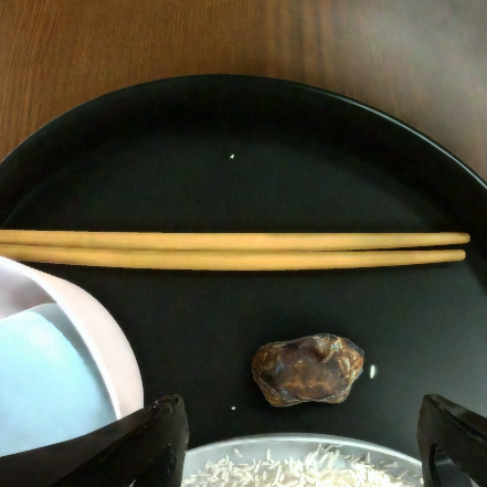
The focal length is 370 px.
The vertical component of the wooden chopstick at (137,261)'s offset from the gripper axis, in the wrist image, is eighteen millimetres up.
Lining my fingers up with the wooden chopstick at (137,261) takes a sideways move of seventy millimetres left.
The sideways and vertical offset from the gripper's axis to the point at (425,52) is sixty-four millimetres right and one hundred fifteen millimetres up.
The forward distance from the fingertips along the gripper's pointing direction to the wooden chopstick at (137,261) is seventy-four millimetres.
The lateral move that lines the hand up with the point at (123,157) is eighty-four millimetres left.
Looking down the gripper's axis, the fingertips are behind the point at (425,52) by one hundred twelve millimetres.
